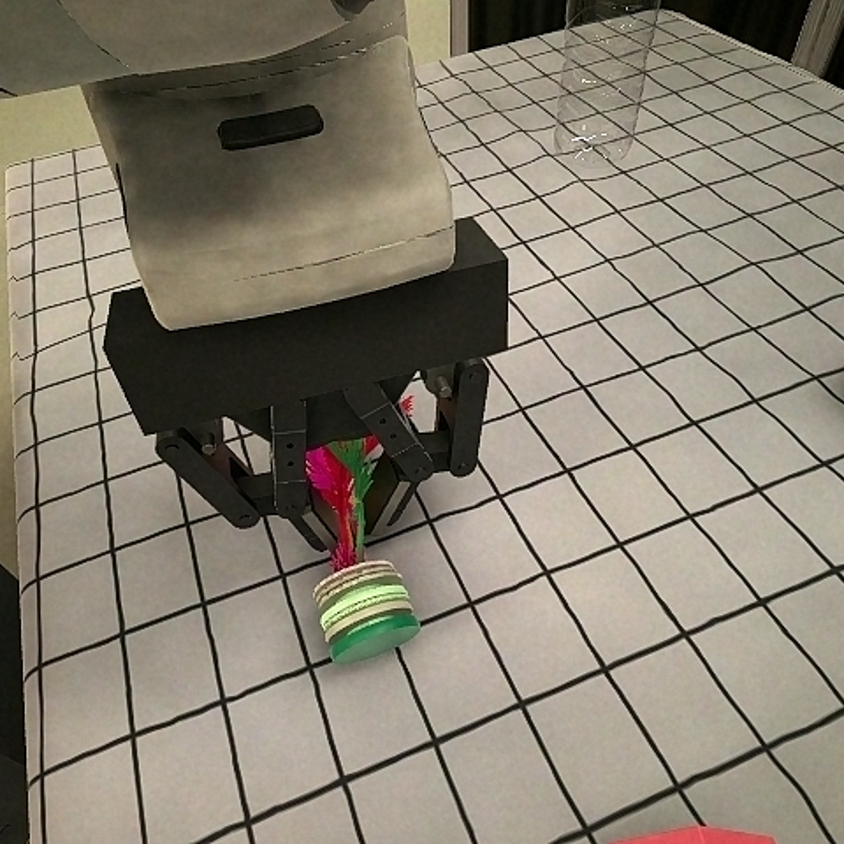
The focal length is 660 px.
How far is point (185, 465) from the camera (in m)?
0.25
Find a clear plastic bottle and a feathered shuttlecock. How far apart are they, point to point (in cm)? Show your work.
Clear plastic bottle: at (602, 69), depth ≈ 46.8 cm
Feathered shuttlecock: at (371, 630), depth ≈ 25.2 cm
Gap in the image plane ≈ 36.7 cm
Depth gap = 46.8 - 25.2 = 21.6 cm
Straight-line distance = sqrt(gap in the image plane^2 + depth gap^2) = sqrt(36.7^2 + 21.6^2) = 42.6 cm
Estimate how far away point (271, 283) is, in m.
0.13
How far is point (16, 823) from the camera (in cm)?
49.8
